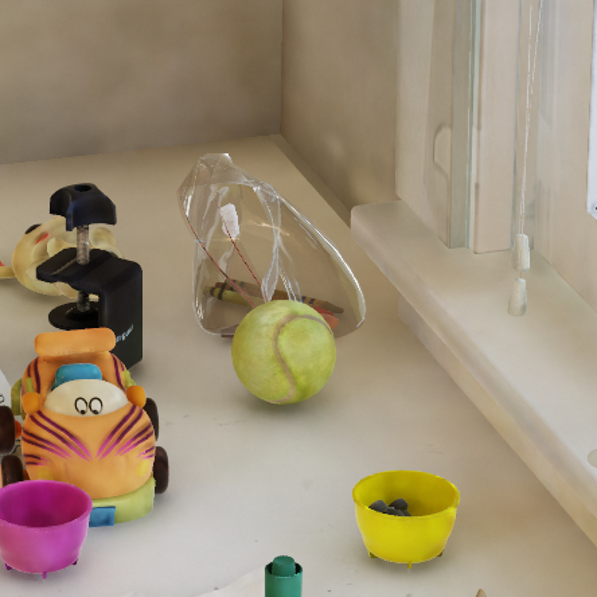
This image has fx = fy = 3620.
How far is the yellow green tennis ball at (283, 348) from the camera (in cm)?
222.8
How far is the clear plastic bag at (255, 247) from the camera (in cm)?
240.5
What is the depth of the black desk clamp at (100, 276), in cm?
228.8
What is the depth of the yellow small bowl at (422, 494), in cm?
202.3
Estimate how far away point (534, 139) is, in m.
2.236
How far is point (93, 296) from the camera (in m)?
2.347
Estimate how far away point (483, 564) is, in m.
2.045
